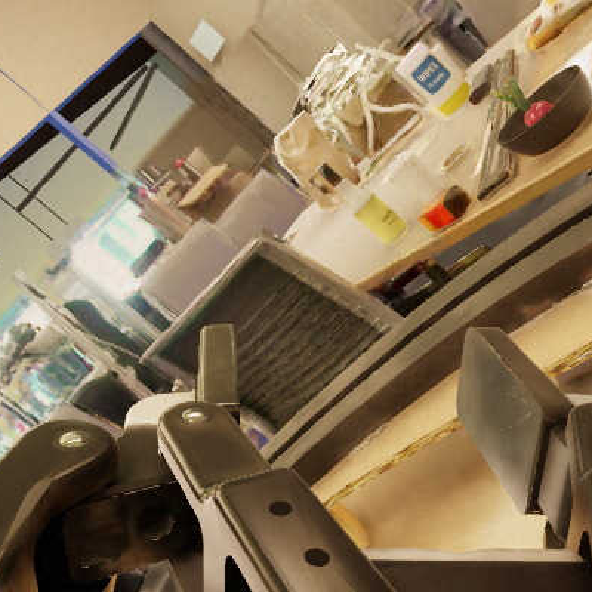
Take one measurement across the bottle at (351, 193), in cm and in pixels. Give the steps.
Actual size ≈ 23.9 cm
Edges: (319, 165), (399, 236)
Size in pixels = √((399 − 319)² + (236 − 165)²) = 107 px
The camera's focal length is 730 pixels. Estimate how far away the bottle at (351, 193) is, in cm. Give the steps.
Distance = focal length × actual size / size in pixels = 730 × 23.9 / 107 = 163.1 cm
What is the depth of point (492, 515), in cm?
38.4
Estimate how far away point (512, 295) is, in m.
0.371
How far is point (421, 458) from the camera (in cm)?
48.9
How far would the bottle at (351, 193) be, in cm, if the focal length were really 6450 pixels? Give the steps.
Distance = focal length × actual size / size in pixels = 6450 × 23.9 / 107 = 1440.7 cm
